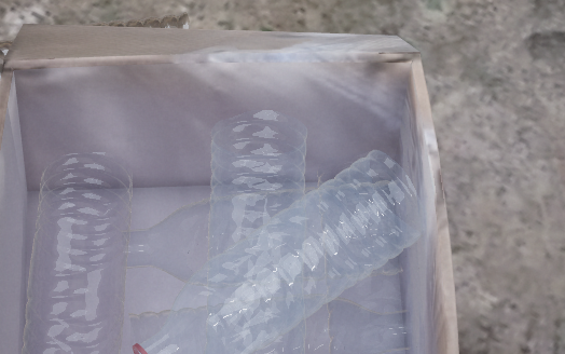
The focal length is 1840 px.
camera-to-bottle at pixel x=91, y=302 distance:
1.2 meters
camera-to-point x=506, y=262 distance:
1.3 meters
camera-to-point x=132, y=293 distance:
1.3 meters
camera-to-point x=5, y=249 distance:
1.1 meters
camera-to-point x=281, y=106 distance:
1.2 meters
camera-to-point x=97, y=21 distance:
1.4 meters
